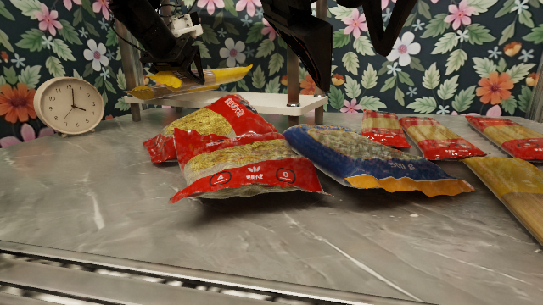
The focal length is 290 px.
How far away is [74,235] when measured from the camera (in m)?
0.27

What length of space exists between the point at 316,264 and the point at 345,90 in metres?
0.72

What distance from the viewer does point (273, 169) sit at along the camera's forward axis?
308 millimetres

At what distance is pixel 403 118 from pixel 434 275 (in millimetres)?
508

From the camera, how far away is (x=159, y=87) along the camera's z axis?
68.0 cm

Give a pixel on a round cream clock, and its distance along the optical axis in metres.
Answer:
(72, 103), 0.619 metres

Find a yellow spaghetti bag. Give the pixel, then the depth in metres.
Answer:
[211, 78], 0.648 metres

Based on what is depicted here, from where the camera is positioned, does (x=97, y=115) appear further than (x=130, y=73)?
No

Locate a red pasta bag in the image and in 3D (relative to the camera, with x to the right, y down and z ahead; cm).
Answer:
(209, 177), at (-6.2, 2.5, 28.7)

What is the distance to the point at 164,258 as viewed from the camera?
9.35 inches

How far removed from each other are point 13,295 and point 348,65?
0.85m

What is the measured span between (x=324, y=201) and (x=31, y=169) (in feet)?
1.47

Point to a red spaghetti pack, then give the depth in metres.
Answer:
(495, 128), 0.549 metres

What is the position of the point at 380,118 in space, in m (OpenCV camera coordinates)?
(0.249, -0.079, 0.655)

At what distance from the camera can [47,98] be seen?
584 mm

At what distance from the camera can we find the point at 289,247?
0.25m

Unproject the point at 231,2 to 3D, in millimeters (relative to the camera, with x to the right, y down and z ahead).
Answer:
(-122, -456, 867)

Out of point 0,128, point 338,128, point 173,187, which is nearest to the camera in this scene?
point 173,187

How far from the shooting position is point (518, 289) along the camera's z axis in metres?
0.20

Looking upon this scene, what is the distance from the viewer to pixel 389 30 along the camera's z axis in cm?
24.1

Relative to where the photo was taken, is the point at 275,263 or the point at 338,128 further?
the point at 338,128
